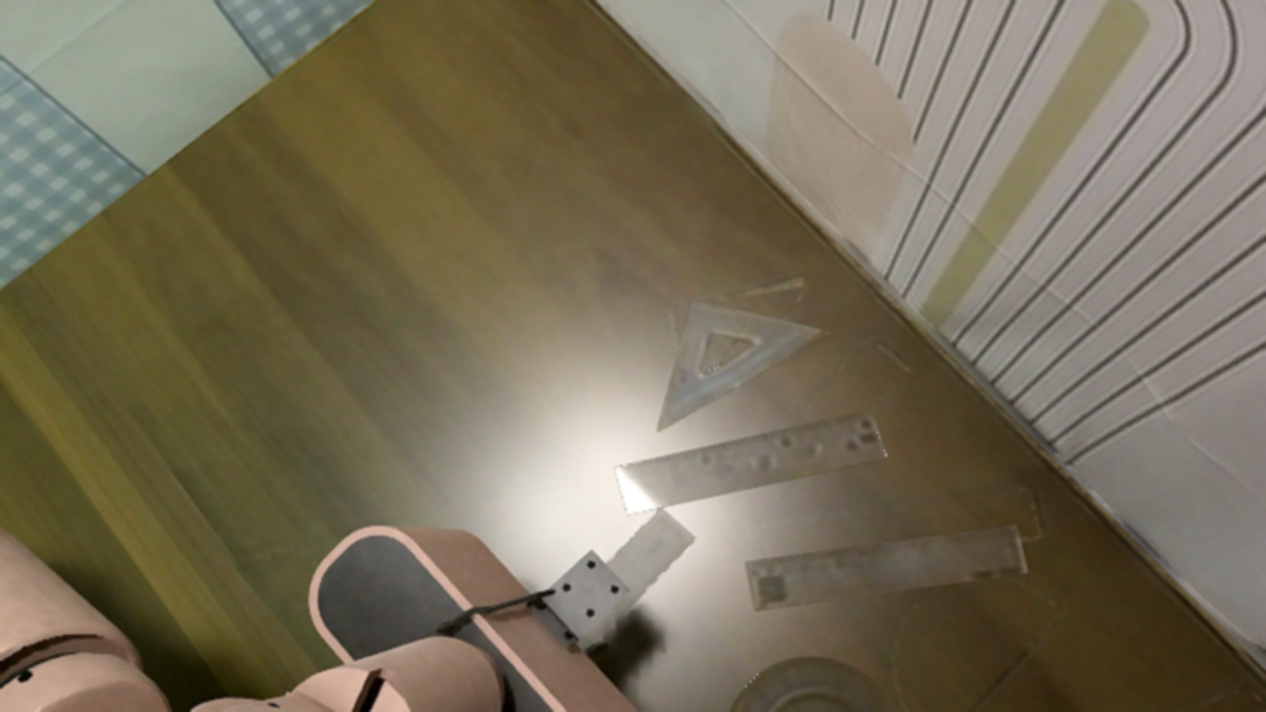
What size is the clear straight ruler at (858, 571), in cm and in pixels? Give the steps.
Real size ~ 15.9 cm
Endpoints: (750, 586), (1023, 549)
Size in the image = sqrt((1023 - 750)**2 + (586 - 549)**2) = 275 px
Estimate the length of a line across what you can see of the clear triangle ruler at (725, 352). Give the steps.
Real size ~ 6.2 cm
Endpoints: (694, 298), (744, 383)
Size in the image = sqrt((744 - 694)**2 + (383 - 298)**2) = 99 px
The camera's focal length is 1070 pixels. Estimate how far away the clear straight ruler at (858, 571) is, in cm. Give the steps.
Depth = focal length * real size / size in the image = 1070 * 15.9 / 275 = 61.9 cm
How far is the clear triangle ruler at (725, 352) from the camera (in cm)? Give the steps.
Depth = focal length * real size / size in the image = 1070 * 6.2 / 99 = 67.0 cm
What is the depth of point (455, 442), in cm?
65.9
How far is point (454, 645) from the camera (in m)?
0.38
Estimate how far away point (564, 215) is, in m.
0.69
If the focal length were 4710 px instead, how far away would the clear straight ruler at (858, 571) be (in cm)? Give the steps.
Depth = focal length * real size / size in the image = 4710 * 15.9 / 275 = 272.3 cm
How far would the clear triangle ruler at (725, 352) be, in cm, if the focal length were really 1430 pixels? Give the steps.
Depth = focal length * real size / size in the image = 1430 * 6.2 / 99 = 89.6 cm
